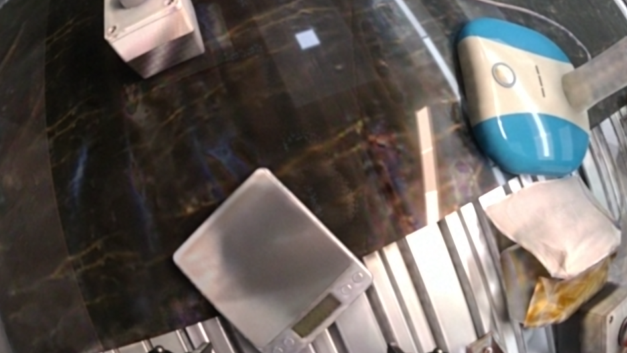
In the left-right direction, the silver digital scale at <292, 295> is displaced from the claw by 0.6 cm to the left.
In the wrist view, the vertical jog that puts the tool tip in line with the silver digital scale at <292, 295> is 2.4 cm up.
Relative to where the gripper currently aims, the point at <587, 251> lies 24.1 cm to the right and 4.5 cm up.
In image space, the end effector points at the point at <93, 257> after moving up.
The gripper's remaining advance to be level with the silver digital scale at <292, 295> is 4.8 cm.
